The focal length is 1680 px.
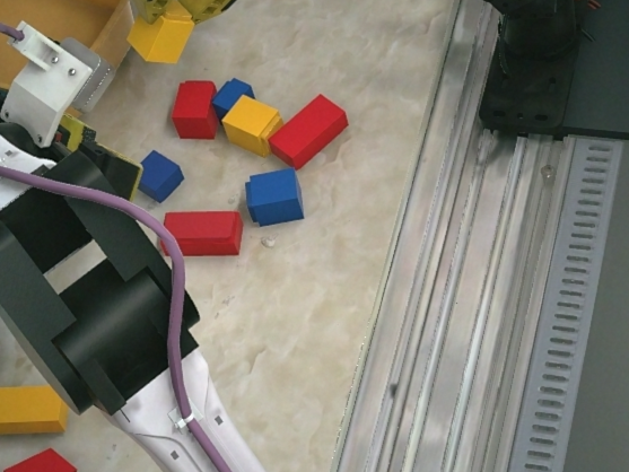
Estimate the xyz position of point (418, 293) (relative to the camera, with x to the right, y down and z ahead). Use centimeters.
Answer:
(8.5, 4.7, 138.2)

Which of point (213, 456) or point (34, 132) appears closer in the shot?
point (213, 456)

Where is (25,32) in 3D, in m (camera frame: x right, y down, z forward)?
(-0.207, -0.146, 1.209)

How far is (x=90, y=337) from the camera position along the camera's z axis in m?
0.945

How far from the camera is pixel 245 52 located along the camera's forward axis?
152.5cm

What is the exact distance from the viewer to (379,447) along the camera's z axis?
1310 mm

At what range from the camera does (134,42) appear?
135.5 centimetres

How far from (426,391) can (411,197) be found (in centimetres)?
19.2

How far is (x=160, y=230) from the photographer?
0.926 m

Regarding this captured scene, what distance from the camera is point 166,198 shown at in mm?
1448

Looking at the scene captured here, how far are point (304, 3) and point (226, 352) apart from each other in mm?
369

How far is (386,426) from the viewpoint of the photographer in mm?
1319

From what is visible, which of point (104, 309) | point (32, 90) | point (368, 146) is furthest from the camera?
point (368, 146)

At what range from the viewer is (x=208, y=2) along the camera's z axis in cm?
134.2

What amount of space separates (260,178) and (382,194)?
4.06 inches

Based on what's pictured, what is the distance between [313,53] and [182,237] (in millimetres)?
230

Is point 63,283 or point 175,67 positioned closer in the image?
point 63,283
